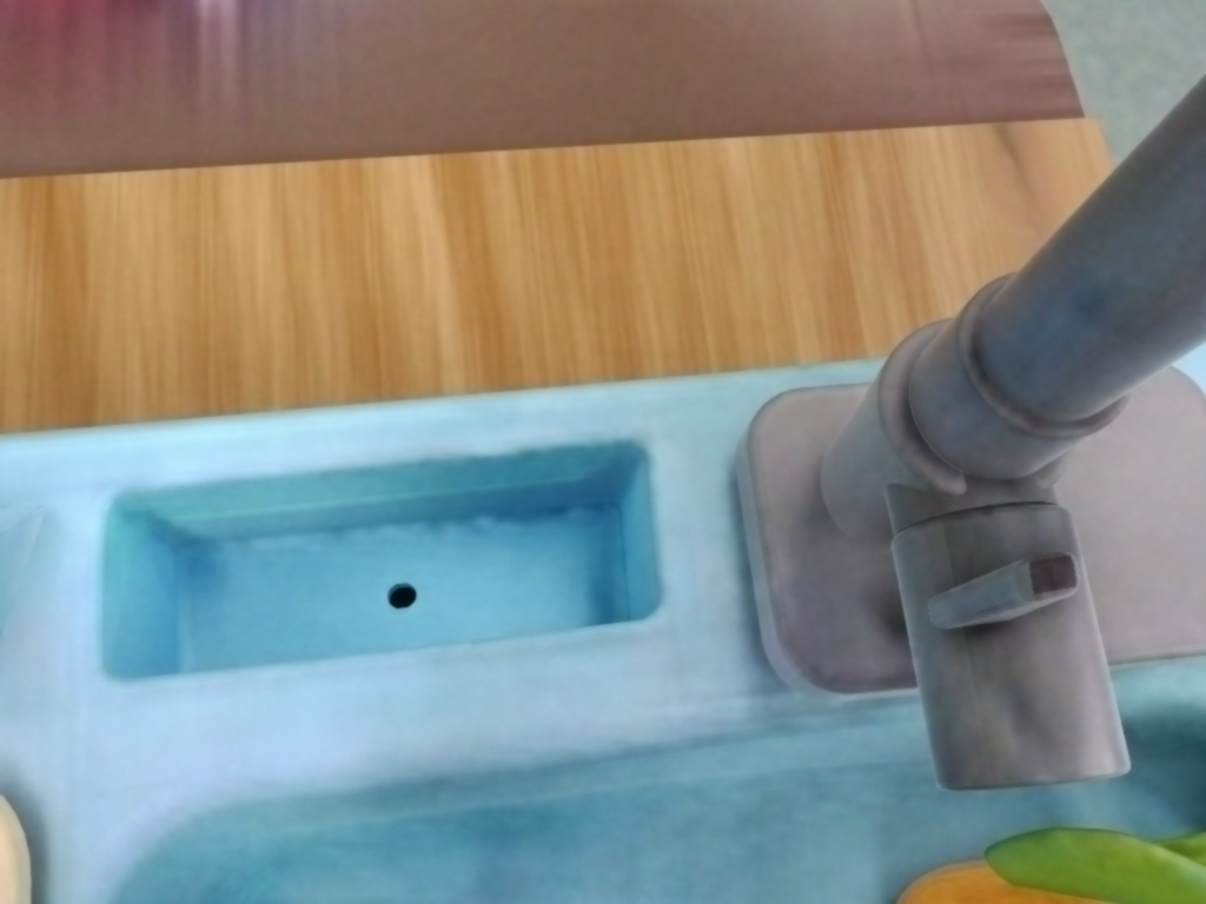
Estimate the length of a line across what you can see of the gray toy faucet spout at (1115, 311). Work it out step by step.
Physical size: about 1.7 cm
Opposite edges: (1048, 240), (1168, 366)
Size in pixels = sqrt((1168 - 1048)^2 + (366 - 240)^2) = 174 px
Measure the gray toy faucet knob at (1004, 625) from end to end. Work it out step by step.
Physical size: about 3.5 cm
Opposite edges: (983, 509), (1035, 786)
Size in pixels = sqrt((1035 - 983)^2 + (786 - 509)^2) = 282 px
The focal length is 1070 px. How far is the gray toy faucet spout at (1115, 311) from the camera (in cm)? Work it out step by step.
Distance = focal length * physical size / size in pixels = 1070 * 1.7 / 174 = 10.5 cm
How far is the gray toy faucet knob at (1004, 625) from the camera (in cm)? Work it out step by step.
Distance = focal length * physical size / size in pixels = 1070 * 3.5 / 282 = 13.3 cm
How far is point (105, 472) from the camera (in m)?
0.186
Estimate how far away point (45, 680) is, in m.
0.175
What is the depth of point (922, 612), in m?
0.144
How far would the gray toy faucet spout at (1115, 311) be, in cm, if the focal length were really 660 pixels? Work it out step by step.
Distance = focal length * physical size / size in pixels = 660 * 1.7 / 174 = 6.4 cm
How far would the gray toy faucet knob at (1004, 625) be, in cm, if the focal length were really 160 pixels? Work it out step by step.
Distance = focal length * physical size / size in pixels = 160 * 3.5 / 282 = 2.0 cm
